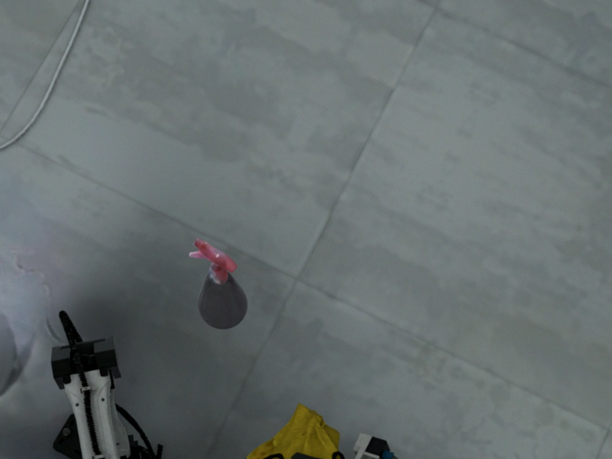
| farther of point (85, 385) and the spray bottle at (217, 314) | The spray bottle at (217, 314). |
| farther of point (141, 447) and point (111, 424) | Point (141, 447). |
| spatial distance point (81, 370) to the spray bottle at (217, 314) | 0.49m. |
| camera depth of point (274, 458) | 2.23m. |
